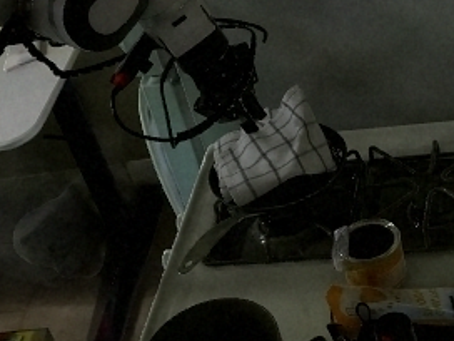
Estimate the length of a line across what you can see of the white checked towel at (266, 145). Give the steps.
Real span ≈ 16.7 cm
Edges: (213, 166), (319, 125)
Span in the image = sqrt((319 - 213)^2 + (166 - 125)^2) = 114 px
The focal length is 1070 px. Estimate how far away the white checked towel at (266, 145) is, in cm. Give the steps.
Depth = focal length * real span / span in the image = 1070 * 16.7 / 114 = 156.7 cm
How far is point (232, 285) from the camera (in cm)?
150.1
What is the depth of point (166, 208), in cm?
322.7
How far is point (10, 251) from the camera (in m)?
3.226
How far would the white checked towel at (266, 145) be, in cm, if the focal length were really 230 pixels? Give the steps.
Depth = focal length * real span / span in the image = 230 * 16.7 / 114 = 33.7 cm
